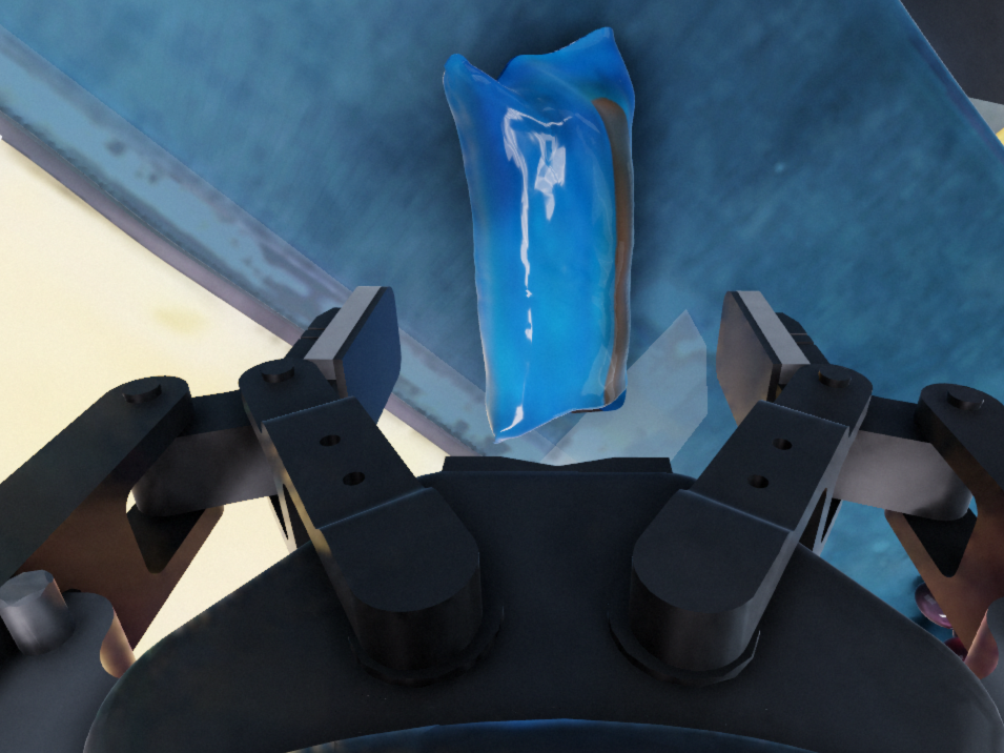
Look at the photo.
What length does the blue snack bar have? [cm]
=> About 10 cm
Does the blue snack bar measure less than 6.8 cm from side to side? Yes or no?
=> Yes
